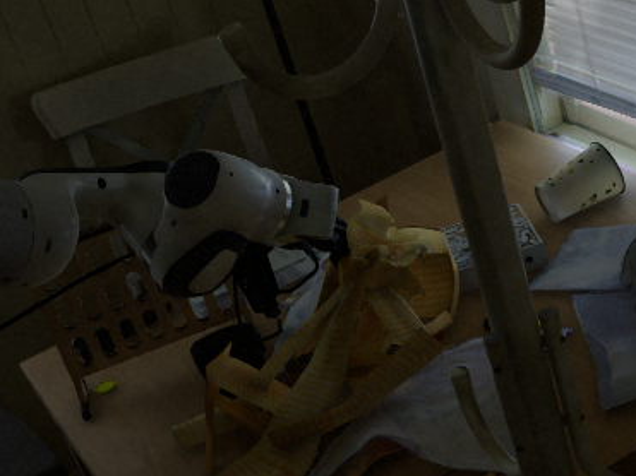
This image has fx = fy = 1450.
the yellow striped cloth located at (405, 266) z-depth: 5.8 ft.
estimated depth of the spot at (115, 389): 6.7 ft.
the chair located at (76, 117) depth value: 9.2 ft.
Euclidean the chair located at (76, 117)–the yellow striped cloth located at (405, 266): 4.0 ft.
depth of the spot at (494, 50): 3.2 ft.
